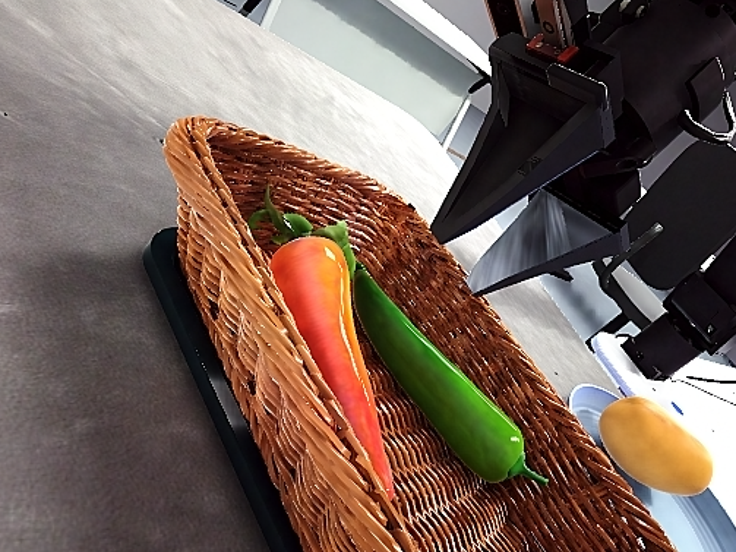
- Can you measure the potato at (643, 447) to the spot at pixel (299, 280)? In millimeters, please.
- Roughly 314 millimetres in a straight line.
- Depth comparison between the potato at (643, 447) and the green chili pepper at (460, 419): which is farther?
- My answer is the potato.
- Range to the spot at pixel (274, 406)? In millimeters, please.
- Looks like 228 millimetres.
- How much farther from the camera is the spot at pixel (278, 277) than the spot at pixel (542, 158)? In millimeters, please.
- The gap is 57 millimetres.
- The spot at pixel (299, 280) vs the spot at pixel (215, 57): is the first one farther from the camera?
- no
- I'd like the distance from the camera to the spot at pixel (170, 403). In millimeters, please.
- Somewhere near 240 millimetres.
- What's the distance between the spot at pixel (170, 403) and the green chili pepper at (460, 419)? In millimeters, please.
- I'd say 140 millimetres.
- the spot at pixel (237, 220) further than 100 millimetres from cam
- yes
